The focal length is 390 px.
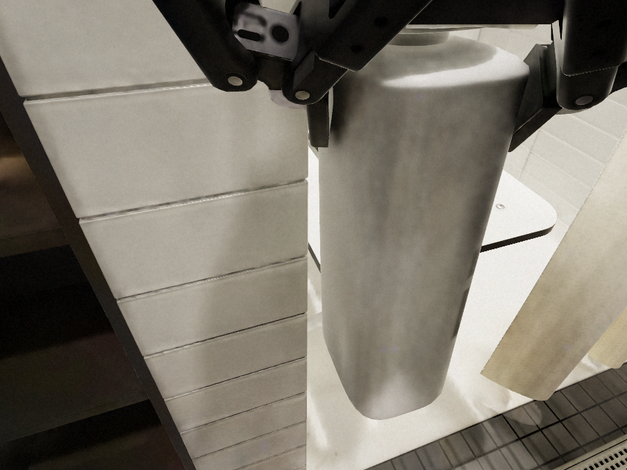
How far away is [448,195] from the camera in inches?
5.29

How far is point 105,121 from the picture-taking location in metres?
0.20

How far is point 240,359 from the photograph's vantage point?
0.38 m

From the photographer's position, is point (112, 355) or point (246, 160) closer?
point (246, 160)

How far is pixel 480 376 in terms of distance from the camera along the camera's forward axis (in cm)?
86.8

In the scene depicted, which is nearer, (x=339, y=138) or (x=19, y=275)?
(x=339, y=138)

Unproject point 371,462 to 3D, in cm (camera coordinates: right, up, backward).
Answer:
(10.7, -41.8, -73.4)

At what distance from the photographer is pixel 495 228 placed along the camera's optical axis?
0.50 meters

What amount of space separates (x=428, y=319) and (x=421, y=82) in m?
0.10

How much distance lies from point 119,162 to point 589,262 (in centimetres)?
61.2

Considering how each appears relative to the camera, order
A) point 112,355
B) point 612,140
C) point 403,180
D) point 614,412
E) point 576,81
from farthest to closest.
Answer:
1. point 612,140
2. point 614,412
3. point 112,355
4. point 403,180
5. point 576,81

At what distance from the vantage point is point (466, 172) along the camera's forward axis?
13.1 cm

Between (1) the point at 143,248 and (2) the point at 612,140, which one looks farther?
(2) the point at 612,140

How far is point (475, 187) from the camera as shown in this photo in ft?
0.45

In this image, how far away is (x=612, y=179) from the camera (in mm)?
493

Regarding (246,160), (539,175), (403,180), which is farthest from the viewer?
(539,175)

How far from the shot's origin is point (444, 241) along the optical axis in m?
0.15

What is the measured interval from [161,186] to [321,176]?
0.362 ft

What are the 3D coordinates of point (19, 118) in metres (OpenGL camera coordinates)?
(-0.172, 0.068, -0.226)

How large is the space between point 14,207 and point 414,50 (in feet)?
1.02

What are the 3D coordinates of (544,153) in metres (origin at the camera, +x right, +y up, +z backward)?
(0.695, 0.248, -1.170)

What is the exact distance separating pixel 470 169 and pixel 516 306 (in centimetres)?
102.6

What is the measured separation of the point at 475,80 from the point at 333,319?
0.461 feet
